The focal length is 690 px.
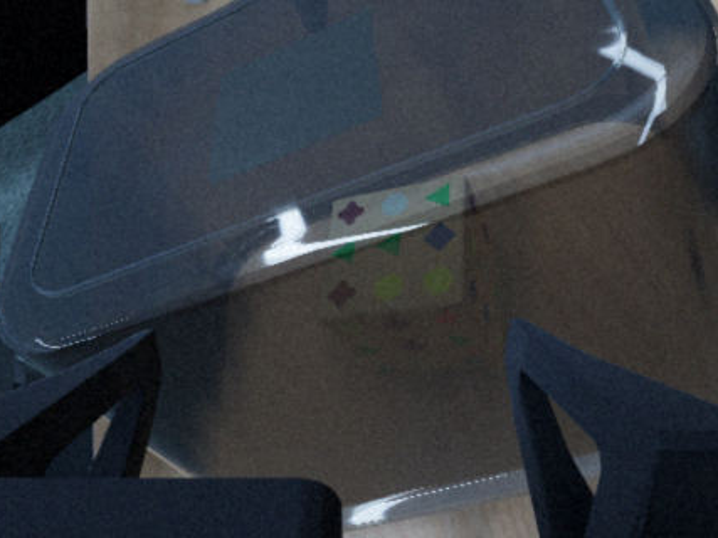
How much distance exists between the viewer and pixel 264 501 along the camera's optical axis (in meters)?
0.092

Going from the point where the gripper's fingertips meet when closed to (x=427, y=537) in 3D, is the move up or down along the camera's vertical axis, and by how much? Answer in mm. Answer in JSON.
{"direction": "down", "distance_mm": 79}

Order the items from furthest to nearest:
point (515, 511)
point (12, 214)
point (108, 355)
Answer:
point (12, 214), point (515, 511), point (108, 355)

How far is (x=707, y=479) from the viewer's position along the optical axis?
0.100m

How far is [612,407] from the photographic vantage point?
111 millimetres

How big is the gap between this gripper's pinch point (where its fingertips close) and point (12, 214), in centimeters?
168.2

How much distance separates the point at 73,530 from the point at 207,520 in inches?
0.70

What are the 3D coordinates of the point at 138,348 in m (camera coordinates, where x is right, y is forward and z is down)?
(-0.051, 0.159, 0.019)

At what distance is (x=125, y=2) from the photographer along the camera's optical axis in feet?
1.953

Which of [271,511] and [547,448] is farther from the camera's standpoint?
[547,448]

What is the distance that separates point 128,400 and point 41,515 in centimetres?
7.3

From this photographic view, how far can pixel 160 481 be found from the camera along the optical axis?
0.312 feet

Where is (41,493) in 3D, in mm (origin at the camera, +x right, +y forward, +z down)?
(-43, 94, 31)

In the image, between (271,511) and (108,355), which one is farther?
(108,355)

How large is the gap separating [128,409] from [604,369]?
0.350 ft

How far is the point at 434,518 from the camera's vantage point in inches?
10.08

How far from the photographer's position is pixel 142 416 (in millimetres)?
162

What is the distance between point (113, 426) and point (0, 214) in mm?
1712

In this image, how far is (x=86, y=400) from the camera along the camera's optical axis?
0.434ft

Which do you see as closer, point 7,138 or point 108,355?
point 108,355

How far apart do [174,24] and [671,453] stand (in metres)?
0.527

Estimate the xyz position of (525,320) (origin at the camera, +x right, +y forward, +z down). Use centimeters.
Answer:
(4.1, 16.9, 1.3)

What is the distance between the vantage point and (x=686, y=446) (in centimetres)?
9.7

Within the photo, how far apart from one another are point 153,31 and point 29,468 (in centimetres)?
50.0

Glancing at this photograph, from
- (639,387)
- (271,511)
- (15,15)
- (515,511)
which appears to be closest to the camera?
(271,511)

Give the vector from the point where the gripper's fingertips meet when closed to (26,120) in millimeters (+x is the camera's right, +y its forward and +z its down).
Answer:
(-896, 1686, -423)

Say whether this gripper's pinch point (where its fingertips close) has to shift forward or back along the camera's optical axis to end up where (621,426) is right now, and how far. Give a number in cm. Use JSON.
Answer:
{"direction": "back", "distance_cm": 6.8}
